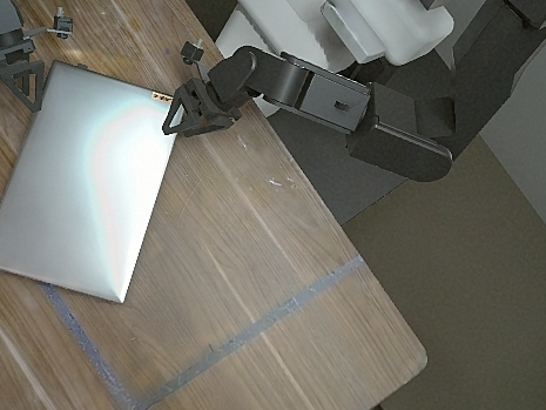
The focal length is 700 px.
What depth does the camera see the laptop near <93, 143> at?
Answer:
roughly 1172 mm
Depth estimate for the spot at pixel <228, 357>, please.
Answer:
roughly 1150 mm
Estimate how far from the lens the spot at pixel <130, 385> is.
Answer:
roughly 1119 mm
Compute the depth of the spot at pixel <242, 168> in camera coordinates.
Answer:
roughly 1221 mm
I want to know how far the spot at pixel <5, 287> is from the camera.
Answer:
roughly 1124 mm
